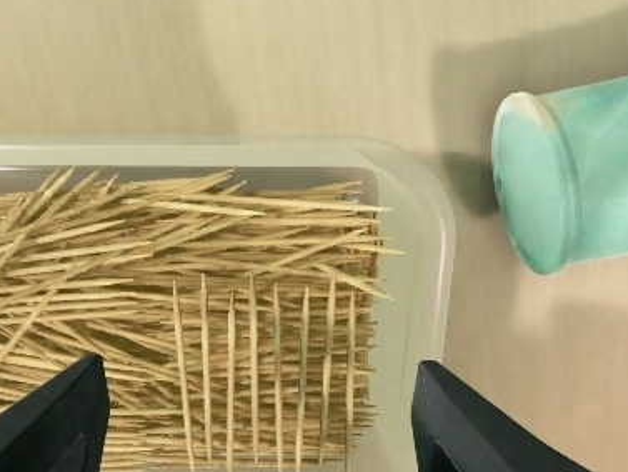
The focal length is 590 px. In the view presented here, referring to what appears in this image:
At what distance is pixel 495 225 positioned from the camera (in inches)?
7.83

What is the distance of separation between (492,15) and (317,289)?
93 mm

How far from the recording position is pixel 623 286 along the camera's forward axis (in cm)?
20.8

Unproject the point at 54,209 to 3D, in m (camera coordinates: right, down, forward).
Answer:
(-0.072, -0.007, 0.157)

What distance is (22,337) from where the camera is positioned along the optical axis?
16.3 cm

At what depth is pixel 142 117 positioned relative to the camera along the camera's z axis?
181mm

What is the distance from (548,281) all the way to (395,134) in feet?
0.237

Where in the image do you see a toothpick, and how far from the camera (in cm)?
(350,421), 17.1 cm

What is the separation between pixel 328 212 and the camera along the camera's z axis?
171 mm

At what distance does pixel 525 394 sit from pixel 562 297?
3.8cm

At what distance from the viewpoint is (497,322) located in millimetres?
210

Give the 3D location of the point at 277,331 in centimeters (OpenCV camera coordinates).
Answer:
(-1.1, 2.6, 16.1)

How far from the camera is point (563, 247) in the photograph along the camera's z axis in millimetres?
150

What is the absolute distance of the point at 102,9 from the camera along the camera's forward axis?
17.1 centimetres
